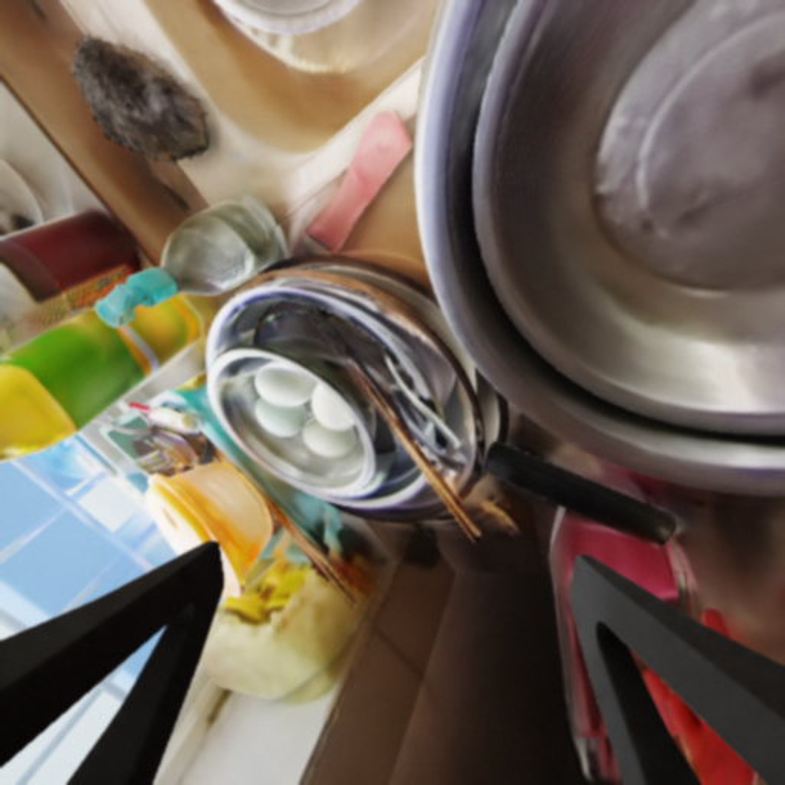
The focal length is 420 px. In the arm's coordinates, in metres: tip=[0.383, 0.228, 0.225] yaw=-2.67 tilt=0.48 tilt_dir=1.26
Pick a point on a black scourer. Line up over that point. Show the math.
Black scourer: pixel (137, 106)
Where the gripper would land: (530, 249)
Gap right in the picture ≈ -0.342 m
Gap up in the picture ≈ 0.061 m
Picture right, in the arm's axes = (cos(yaw), sin(yaw)) = (cos(-2.67), sin(-2.67)) = (-0.891, -0.454)
Picture up, in the arm's axes = (-sin(yaw), cos(yaw)) = (0.454, -0.891)
Move = gap right × picture right + gap up × picture up = -0.342 × (-0.891, -0.454) + 0.061 × (0.454, -0.891) = (0.332, 0.101) m
Target = tip + move = (0.383, 0.228) + (0.332, 0.101) = (0.715, 0.329) m
Length of the move = √(0.332² + 0.101²) = 0.347 m
Lined up already (within 0.02 m)? 0.347 ≥ 0.02, so no
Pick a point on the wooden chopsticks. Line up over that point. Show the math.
Wooden chopsticks: pixel (384, 405)
Where the gripper would land: (530, 249)
Gap right in the picture ≈ -0.086 m
Gap up in the picture ≈ -0.128 m
Picture right, in the arm's axes = (cos(yaw), sin(yaw)) = (cos(-2.67), sin(-2.67)) = (-0.891, -0.454)
Picture up, in the arm's axes = (-sin(yaw), cos(yaw)) = (0.454, -0.891)
Move = gap right × picture right + gap up × picture up = -0.086 × (-0.891, -0.454) + (-0.128) × (0.454, -0.891) = (0.019, 0.153) m
Target = tip + move = (0.383, 0.228) + (0.019, 0.153) = (0.402, 0.381) m
Length of the move = √(0.019² + 0.153²) = 0.154 m
Lined up already (within 0.02 m)? 0.154 ≥ 0.02, so no
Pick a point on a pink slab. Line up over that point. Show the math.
Pink slab: pixel (376, 158)
Where the gripper would land: (530, 249)
Gap right in the picture ≈ -0.135 m
Gap up in the picture ≈ 0.033 m
Picture right, in the arm's axes = (cos(yaw), sin(yaw)) = (cos(-2.67), sin(-2.67)) = (-0.891, -0.454)
Picture up, in the arm's axes = (-sin(yaw), cos(yaw)) = (0.454, -0.891)
Move = gap right × picture right + gap up × picture up = -0.135 × (-0.891, -0.454) + 0.033 × (0.454, -0.891) = (0.135, 0.032) m
Target = tip + move = (0.383, 0.228) + (0.135, 0.032) = (0.518, 0.260) m
Length of the move = √(0.135² + 0.032²) = 0.139 m
Lined up already (within 0.02 m)? 0.139 ≥ 0.02, so no
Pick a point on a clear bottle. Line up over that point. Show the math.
Clear bottle: pixel (204, 250)
Where the gripper would land: (530, 249)
Gap right in the picture ≈ -0.269 m
Gap up in the picture ≈ -0.038 m
Picture right, in the arm's axes = (cos(yaw), sin(yaw)) = (cos(-2.67), sin(-2.67)) = (-0.891, -0.454)
Picture up, in the arm's axes = (-sin(yaw), cos(yaw)) = (0.454, -0.891)
Move = gap right × picture right + gap up × picture up = -0.269 × (-0.891, -0.454) + (-0.038) × (0.454, -0.891) = (0.222, 0.156) m
Target = tip + move = (0.383, 0.228) + (0.222, 0.156) = (0.605, 0.384) m
Length of the move = √(0.222² + 0.156²) = 0.271 m
Lined up already (within 0.02 m)? 0.271 ≥ 0.02, so no
